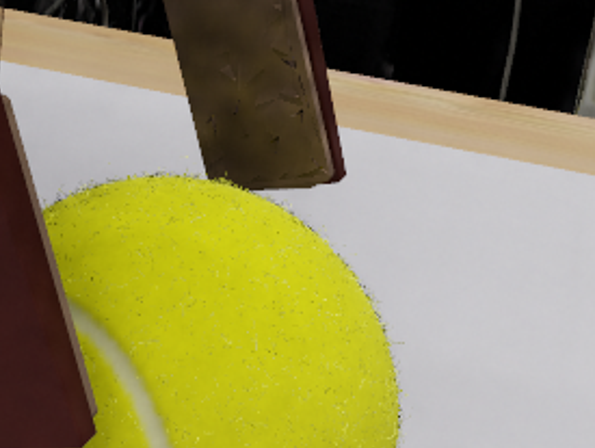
Prompt: Depth estimate for the point at (126, 96), please.
[A] 39.2 cm
[B] 19.6 cm
Response: A

Prompt: How much distance separates the camera from the point at (503, 403)?
[A] 27.4 cm
[B] 52.0 cm
Response: A

Prompt: Please compute the straight-line distance between the point at (386, 256) and the point at (503, 403).
[A] 3.1 cm
[B] 6.0 cm
Response: B

Prompt: what depth is the point at (44, 362) at
[A] 25.1 cm
[B] 15.4 cm
[C] 9.5 cm
[D] 41.0 cm
Response: B

Prompt: How far is the point at (223, 113) located from the point at (340, 107)?
[A] 7.4 cm
[B] 13.1 cm
[C] 4.2 cm
[D] 23.1 cm
Response: D

Prompt: Quick one: the point at (386, 256) nearer the lens than the point at (223, 113)?
[A] No
[B] Yes
Response: A

Prompt: The point at (340, 107) vs the point at (557, 399): how much deeper into the scene is the first?
[A] 4.6 cm
[B] 9.2 cm
[C] 18.3 cm
[D] 2.3 cm
Response: C

Prompt: How long would a straight line from the point at (557, 399) to the point at (126, 96) be?
[A] 7.8 cm
[B] 35.5 cm
[C] 16.6 cm
Response: C

